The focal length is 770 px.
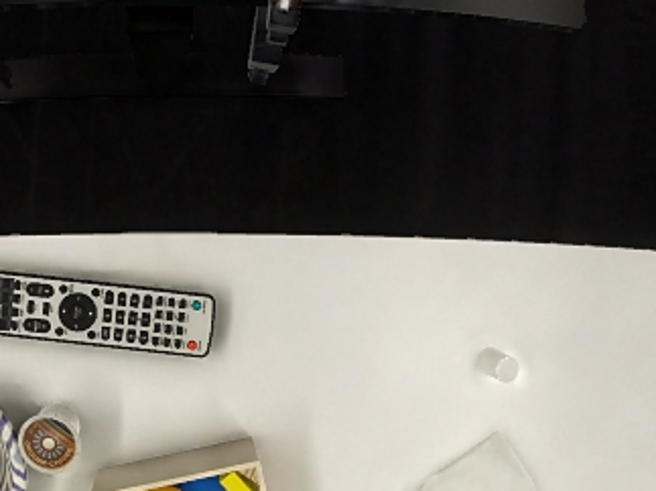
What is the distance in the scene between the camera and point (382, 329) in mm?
631

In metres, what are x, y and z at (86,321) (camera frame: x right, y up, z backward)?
(-0.182, -0.056, -0.561)

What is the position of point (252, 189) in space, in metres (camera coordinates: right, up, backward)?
(-0.131, 0.099, -1.353)

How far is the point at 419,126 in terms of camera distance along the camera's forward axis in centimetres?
140.8

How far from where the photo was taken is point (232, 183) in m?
1.345

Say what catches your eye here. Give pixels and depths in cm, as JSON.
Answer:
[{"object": "remote control", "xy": [155, 309], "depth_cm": 57.2}]

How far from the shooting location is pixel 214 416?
0.607 m

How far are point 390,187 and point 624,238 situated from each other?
0.510 m

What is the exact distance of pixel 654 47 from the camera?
1.504 meters

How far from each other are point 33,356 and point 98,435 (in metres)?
0.083

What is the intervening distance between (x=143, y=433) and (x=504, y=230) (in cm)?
100.2

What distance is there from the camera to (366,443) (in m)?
0.634

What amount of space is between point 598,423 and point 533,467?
0.250 feet

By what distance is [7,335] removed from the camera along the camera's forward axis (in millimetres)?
549

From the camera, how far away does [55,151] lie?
1.281 metres
